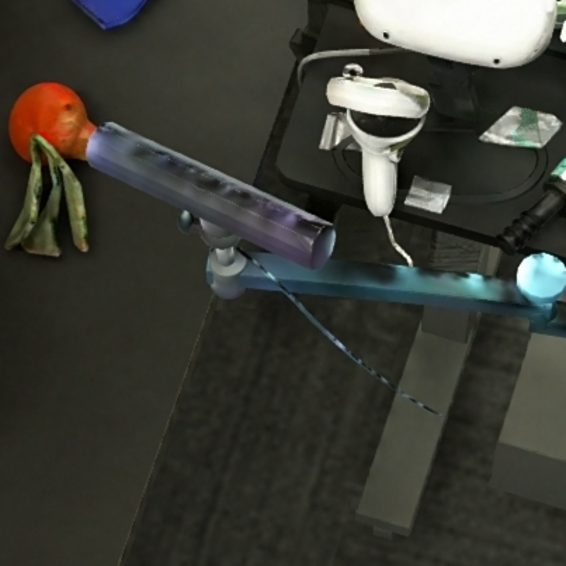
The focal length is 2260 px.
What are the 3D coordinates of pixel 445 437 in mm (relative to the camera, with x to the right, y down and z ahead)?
(211, 200, 2926)

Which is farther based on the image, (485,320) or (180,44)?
(485,320)

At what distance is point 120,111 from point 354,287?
814 millimetres

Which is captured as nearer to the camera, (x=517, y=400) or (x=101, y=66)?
(x=101, y=66)

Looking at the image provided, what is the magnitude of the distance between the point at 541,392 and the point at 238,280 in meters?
1.171

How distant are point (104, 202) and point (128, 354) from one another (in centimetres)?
17.0

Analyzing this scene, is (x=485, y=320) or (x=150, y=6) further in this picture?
(x=485, y=320)

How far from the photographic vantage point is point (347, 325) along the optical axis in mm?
3002

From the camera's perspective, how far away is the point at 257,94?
7.583ft

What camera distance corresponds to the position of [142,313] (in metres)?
2.196

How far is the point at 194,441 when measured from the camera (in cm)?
292.5

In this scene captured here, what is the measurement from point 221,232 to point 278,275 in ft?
0.236

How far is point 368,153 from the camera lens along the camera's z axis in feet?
6.694

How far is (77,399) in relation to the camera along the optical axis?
7.068ft

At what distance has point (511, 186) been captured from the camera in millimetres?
2087

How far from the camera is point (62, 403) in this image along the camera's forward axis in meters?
2.152

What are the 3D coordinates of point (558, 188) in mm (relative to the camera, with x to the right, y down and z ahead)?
(251, -86, 2056)
